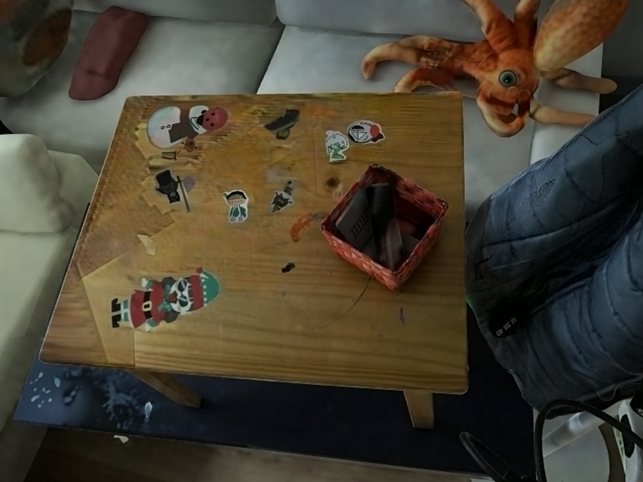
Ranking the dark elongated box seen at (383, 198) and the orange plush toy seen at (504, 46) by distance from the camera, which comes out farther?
The farther one is the orange plush toy.
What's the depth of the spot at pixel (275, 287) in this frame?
Its depth is about 795mm.
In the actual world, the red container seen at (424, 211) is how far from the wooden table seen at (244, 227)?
279mm or so.
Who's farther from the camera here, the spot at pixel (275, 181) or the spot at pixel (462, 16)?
I think the spot at pixel (462, 16).
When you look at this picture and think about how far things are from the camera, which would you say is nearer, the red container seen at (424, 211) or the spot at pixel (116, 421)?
Looks like the red container seen at (424, 211).
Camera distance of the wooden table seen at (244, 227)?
Depth: 849mm.
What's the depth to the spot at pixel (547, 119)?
About 1449mm from the camera.
